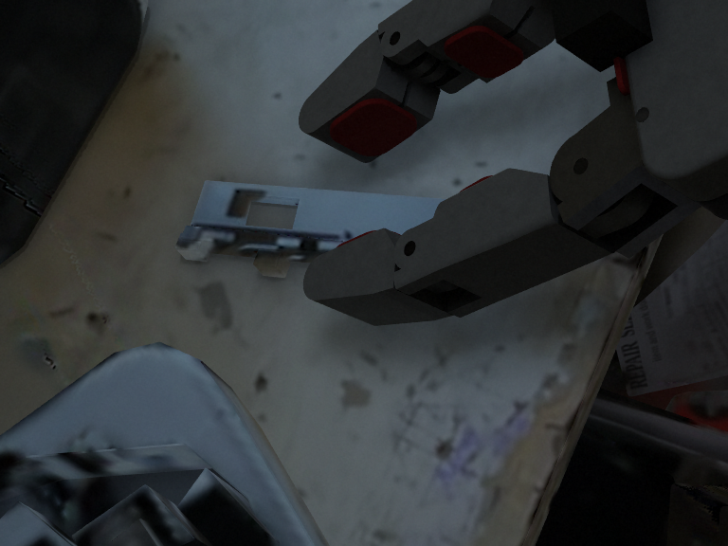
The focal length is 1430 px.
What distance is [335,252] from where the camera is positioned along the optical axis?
0.553 m

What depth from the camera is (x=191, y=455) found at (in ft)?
1.223

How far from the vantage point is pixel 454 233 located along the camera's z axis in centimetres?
50.7

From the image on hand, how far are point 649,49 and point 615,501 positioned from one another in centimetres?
24.8

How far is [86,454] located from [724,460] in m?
0.346

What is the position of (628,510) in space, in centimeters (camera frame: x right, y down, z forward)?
(11.8, 10.6, 63.6)

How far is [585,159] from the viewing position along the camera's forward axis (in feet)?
1.553

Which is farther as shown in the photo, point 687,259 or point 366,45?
point 687,259

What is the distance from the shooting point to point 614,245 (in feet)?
1.610

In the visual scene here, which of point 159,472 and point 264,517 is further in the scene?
point 159,472

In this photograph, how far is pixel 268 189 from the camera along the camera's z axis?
63.2cm

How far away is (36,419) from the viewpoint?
38.3 centimetres

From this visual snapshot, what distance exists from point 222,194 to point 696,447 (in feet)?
0.782

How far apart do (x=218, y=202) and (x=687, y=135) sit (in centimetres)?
25.6

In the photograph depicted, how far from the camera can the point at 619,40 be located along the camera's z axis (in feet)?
1.525

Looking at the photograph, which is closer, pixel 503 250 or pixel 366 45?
pixel 503 250

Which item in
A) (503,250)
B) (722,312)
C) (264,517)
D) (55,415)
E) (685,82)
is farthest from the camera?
(722,312)

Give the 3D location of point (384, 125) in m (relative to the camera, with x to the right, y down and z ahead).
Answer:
(0.008, -0.060, 0.586)

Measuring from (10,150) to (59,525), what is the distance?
1.117 feet

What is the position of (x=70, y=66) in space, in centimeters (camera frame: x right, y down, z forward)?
(-14.4, -10.1, 70.4)

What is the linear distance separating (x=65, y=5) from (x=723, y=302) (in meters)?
0.359

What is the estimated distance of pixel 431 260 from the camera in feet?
1.676

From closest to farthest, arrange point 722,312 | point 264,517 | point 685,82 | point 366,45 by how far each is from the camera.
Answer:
point 264,517 < point 685,82 < point 366,45 < point 722,312
